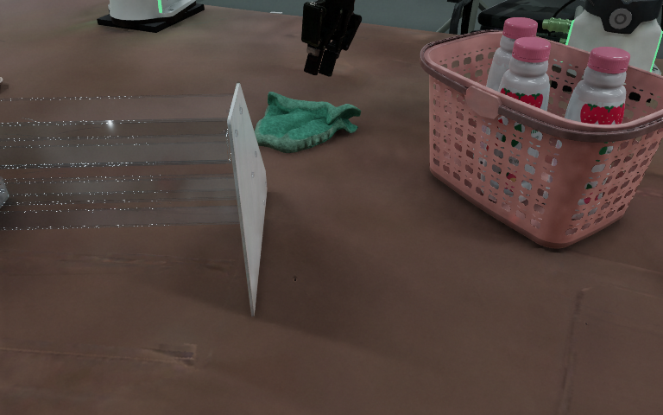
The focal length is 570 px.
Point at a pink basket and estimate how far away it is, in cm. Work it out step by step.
Position in the image: (612, 207)
Edges: (429, 104), (644, 174)
Span in pixels = √((644 − 429)² + (174 − 104)²) = 226 px
Actual span ≈ 27.1 cm
Distance from the camera = focal length × actual span ÷ span in pixels = 570 × 27.1 ÷ 226 = 68.3 cm
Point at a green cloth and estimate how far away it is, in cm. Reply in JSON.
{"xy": [315, 118], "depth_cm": 90.1}
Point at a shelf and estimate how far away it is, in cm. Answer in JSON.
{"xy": [209, 183], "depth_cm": 57.4}
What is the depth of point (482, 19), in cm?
230.9
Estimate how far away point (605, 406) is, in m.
0.486
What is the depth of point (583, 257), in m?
0.649
